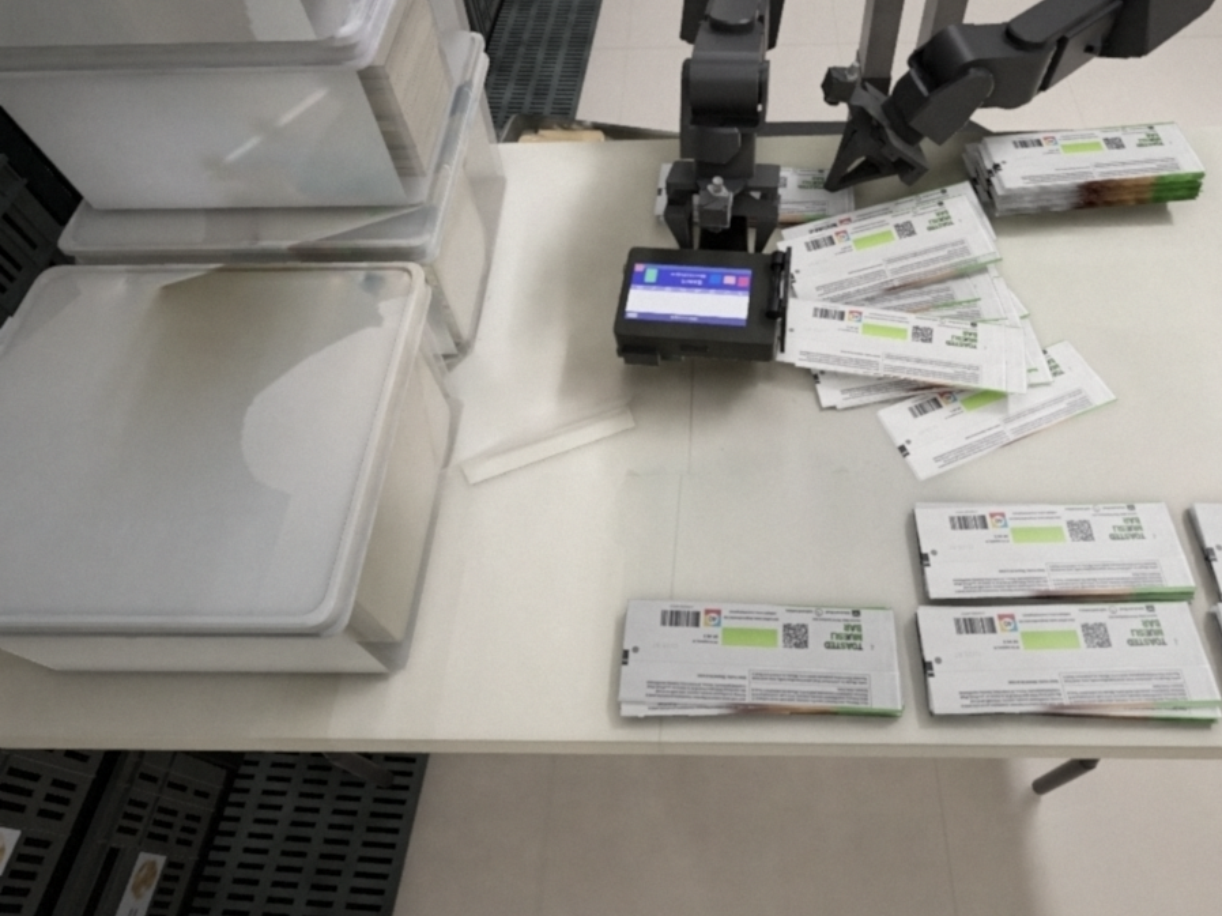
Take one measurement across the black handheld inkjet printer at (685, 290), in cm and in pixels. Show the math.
True size ≈ 15.4 cm
Endpoints: (619, 293), (790, 287)
Apparent size = √((790 - 619)² + (293 - 287)²) = 171 px
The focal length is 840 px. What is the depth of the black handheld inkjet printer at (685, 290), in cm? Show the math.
Distance = focal length × true size / apparent size = 840 × 15.4 / 171 = 75.6 cm
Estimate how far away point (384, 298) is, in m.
0.651
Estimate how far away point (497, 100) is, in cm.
228.0
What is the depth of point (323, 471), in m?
0.566
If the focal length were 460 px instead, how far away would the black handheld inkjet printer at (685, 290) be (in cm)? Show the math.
Distance = focal length × true size / apparent size = 460 × 15.4 / 171 = 41.4 cm
